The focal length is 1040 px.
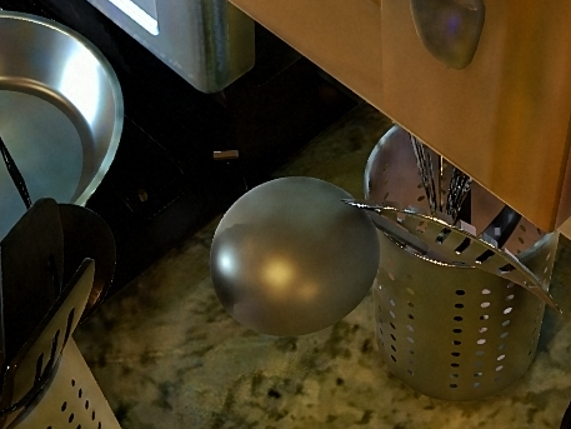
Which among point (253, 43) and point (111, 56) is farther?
point (111, 56)

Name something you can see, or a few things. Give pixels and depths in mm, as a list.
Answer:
- slotted metal utensil (467, 255): 551 mm
- silver ladle (275, 275): 514 mm

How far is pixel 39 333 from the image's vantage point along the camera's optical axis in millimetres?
462

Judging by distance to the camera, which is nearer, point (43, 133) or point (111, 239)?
point (111, 239)

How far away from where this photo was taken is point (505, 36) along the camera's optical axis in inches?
6.26

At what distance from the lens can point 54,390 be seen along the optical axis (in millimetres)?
565

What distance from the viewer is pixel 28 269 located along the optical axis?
0.49 m

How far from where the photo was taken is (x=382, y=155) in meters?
0.64

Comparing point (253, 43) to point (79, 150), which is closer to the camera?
point (253, 43)

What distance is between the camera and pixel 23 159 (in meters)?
0.85

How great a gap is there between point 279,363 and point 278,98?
20.6cm

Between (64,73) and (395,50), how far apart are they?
2.370 feet

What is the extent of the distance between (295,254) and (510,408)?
0.895 feet

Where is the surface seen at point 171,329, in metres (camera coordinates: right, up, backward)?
(-0.083, -0.084, -0.774)

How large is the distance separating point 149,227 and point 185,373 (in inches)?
5.09

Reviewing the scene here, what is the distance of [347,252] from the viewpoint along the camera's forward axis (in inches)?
20.43

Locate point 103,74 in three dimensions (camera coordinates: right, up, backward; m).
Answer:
(-0.144, 0.111, -0.832)

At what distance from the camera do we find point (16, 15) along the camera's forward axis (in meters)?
0.87
